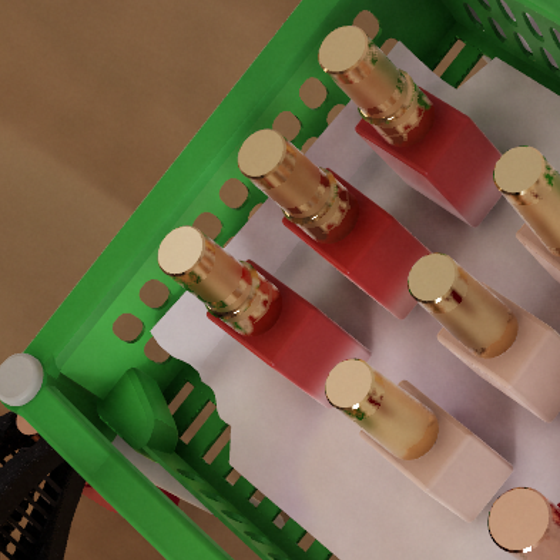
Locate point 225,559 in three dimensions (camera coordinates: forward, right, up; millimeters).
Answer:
(536, -15, -80)

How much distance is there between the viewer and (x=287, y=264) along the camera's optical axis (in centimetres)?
59.4

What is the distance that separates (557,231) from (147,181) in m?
0.328

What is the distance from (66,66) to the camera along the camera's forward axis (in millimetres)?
847

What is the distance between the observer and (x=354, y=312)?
1.896 feet

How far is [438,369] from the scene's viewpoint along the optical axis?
0.556 meters

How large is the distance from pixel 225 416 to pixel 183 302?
0.038 metres

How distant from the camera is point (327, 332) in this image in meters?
0.546

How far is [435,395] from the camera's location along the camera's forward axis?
553mm

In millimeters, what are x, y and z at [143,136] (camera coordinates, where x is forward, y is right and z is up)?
(809, -59, 62)

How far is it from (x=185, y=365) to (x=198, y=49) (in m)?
0.246

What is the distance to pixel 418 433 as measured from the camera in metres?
0.501

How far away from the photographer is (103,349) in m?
0.580

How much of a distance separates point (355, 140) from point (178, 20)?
254 mm
